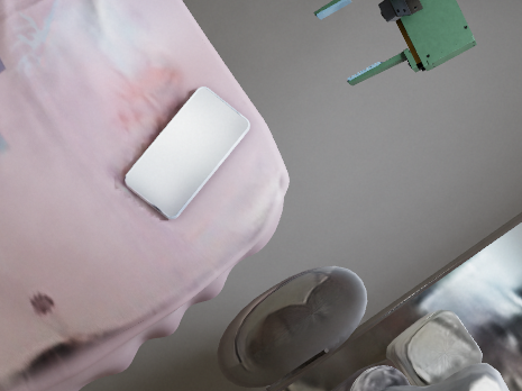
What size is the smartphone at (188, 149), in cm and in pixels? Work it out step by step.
Physical size: about 15.7 cm
Edges: (146, 202), (227, 103)
Size in pixels = sqrt((227 - 146)^2 + (202 - 103)^2) = 128 px
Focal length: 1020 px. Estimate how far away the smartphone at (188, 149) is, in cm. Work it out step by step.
Depth = focal length * physical size / size in pixels = 1020 * 15.7 / 128 = 125.1 cm
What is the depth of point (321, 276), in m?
1.241
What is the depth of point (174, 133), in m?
1.242
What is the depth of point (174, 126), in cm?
124.3
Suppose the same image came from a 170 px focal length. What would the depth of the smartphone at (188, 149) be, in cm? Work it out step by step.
Depth = focal length * physical size / size in pixels = 170 * 15.7 / 128 = 20.9 cm
